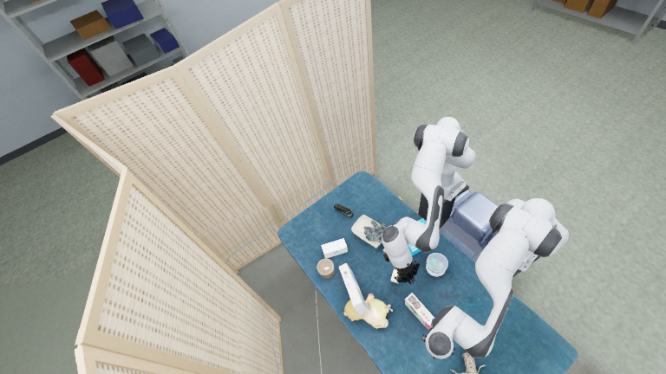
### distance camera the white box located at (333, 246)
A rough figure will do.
approximately 1.7 metres

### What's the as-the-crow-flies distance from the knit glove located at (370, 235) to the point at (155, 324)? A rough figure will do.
approximately 1.1 metres

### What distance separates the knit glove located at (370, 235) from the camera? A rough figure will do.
approximately 1.7 metres

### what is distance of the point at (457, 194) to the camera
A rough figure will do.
approximately 1.9 metres

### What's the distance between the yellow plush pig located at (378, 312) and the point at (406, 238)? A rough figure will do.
approximately 0.4 metres

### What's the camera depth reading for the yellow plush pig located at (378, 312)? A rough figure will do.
approximately 1.5 metres

